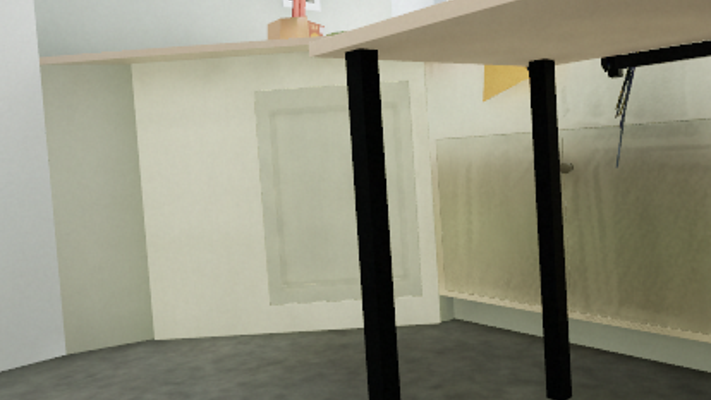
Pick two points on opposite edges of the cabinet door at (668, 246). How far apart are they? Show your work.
True size ≈ 48.5 cm
Edges: (664, 122), (672, 327)
Size in the image = √((672 − 664)² + (327 − 122)²) = 205 px
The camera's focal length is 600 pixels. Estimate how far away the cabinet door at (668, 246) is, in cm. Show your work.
Distance = focal length × true size ÷ size in the image = 600 × 48.5 ÷ 205 = 142.0 cm
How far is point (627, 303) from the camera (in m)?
1.506
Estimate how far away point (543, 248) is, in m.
1.333
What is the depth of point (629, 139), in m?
1.469
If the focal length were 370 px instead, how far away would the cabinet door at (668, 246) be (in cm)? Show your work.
Distance = focal length × true size ÷ size in the image = 370 × 48.5 ÷ 205 = 87.5 cm
